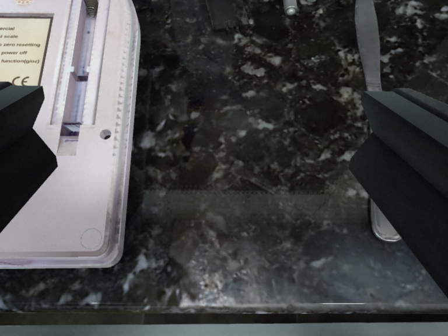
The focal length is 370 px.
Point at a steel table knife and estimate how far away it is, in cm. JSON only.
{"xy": [372, 74], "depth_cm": 27.8}
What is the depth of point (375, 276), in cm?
22.8
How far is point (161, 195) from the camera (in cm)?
24.2
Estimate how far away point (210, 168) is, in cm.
25.0
